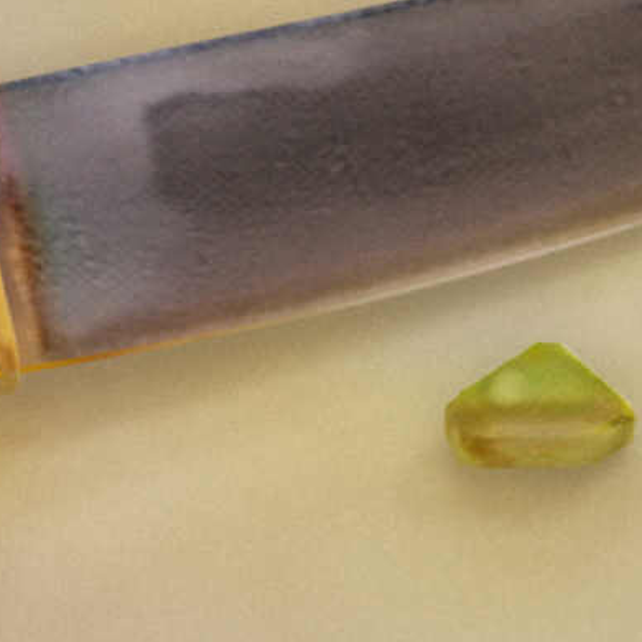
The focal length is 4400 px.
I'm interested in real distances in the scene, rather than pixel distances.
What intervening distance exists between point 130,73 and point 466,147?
0.147 ft

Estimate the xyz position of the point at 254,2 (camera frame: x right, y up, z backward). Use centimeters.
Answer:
(-0.9, 4.3, -59.0)

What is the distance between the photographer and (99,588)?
0.546 metres

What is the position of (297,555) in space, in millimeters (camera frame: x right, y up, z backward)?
(-3, -29, -549)

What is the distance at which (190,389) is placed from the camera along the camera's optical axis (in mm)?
561

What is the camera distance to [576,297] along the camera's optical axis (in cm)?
56.9

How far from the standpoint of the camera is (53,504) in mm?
552

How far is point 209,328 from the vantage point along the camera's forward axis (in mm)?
558

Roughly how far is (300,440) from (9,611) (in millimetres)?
43

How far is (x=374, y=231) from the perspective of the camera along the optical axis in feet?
1.859

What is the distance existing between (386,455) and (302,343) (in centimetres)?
1.9

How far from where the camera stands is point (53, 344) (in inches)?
21.82

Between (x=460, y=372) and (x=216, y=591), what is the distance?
44mm

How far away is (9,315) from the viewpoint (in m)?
0.550
